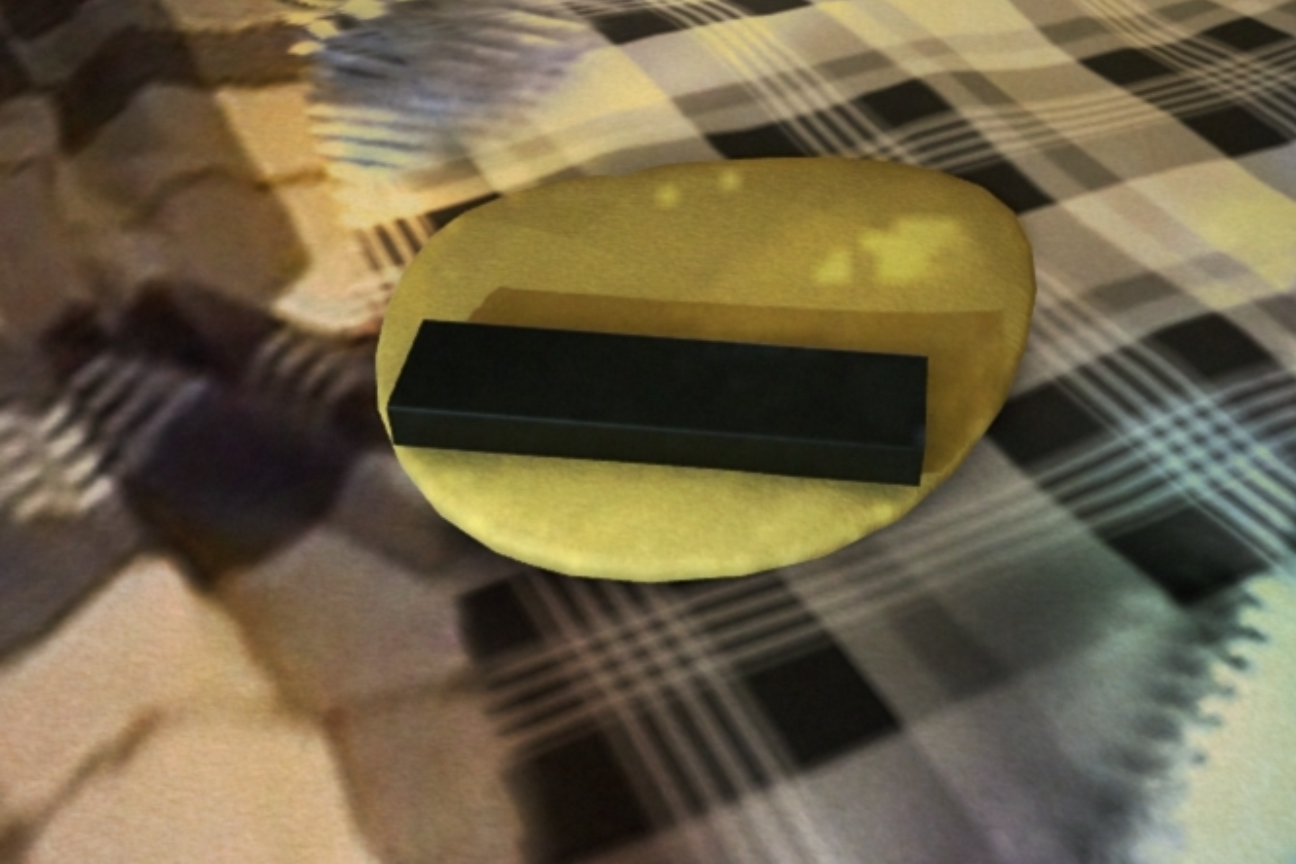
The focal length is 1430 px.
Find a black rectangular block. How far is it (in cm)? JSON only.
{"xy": [666, 417], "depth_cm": 44.6}
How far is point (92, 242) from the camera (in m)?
0.550
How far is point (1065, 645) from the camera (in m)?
0.406
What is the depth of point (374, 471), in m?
0.475
